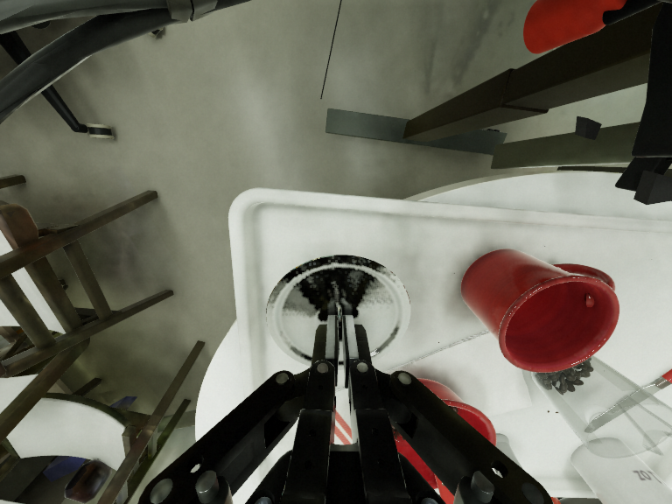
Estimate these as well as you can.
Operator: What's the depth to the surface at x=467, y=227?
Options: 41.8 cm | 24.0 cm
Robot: 24.0 cm
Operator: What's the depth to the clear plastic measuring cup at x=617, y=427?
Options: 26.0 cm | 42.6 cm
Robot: 26.0 cm
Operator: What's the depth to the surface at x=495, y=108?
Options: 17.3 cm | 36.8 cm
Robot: 36.8 cm
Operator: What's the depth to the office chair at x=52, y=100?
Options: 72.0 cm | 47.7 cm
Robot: 72.0 cm
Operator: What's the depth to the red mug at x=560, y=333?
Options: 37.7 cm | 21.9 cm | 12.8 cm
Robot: 21.9 cm
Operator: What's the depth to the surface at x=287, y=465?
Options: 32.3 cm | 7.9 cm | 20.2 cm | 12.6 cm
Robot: 7.9 cm
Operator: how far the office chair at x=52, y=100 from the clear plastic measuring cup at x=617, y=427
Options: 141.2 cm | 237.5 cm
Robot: 141.2 cm
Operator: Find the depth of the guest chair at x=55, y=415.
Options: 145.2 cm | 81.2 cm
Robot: 81.2 cm
